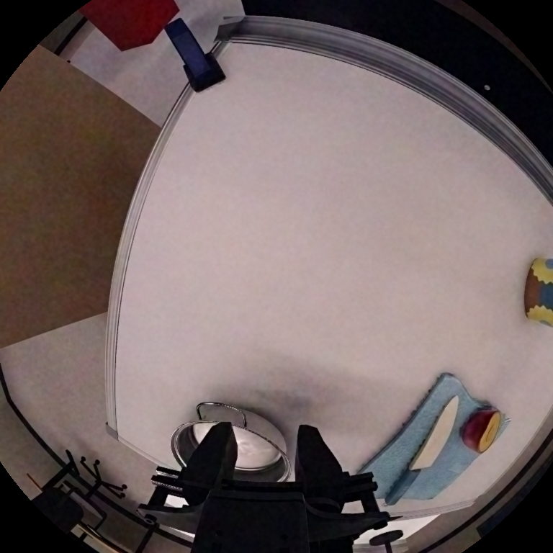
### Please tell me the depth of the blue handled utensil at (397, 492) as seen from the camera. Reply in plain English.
From the lens, the blue handled utensil at (397, 492) is about 12.8 centimeters away.

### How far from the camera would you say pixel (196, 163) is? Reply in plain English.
The distance from the camera to pixel (196, 163) is 14.1 centimeters.

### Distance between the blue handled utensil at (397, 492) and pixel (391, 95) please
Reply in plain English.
The estimated distance from pixel (391, 95) to the blue handled utensil at (397, 492) is 34.9 centimeters.

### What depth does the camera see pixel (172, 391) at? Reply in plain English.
The distance from the camera to pixel (172, 391) is 16.2 centimeters.

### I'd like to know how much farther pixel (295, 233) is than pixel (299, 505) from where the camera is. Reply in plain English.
The additional distance from the camera to pixel (295, 233), beyond pixel (299, 505), is 10.0 centimeters.

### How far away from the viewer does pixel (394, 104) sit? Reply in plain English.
Pixel (394, 104) is at a depth of 12.2 centimeters.

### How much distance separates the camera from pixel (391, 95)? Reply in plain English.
From where the picture was taken, pixel (391, 95) is about 12.1 centimeters away.

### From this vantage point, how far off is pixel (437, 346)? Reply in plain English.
The camera's distance to pixel (437, 346) comes out to 13.7 centimeters.

